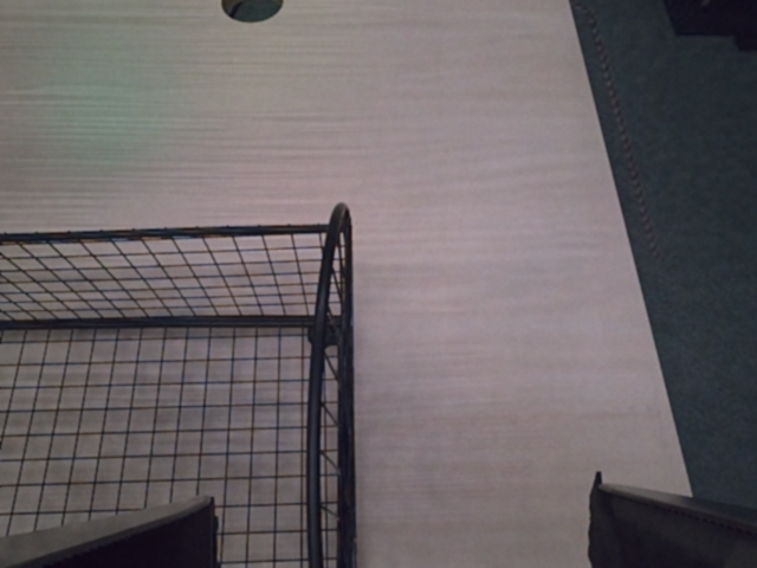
**Could you work out how far sideways the hand has to go to line up with the black wire basket at (324, 327)? Roughly is fine.**
2 centimetres to the left.

**For alignment with the point at (244, 315), is a rightward move of the end effector required?
a: No
b: Yes**
a

**If the hand keeps moving straight where it points, how far until the fingertips are level with the black wire basket at (324, 327)?
a: 2 centimetres
b: 4 centimetres
c: 7 centimetres**
c

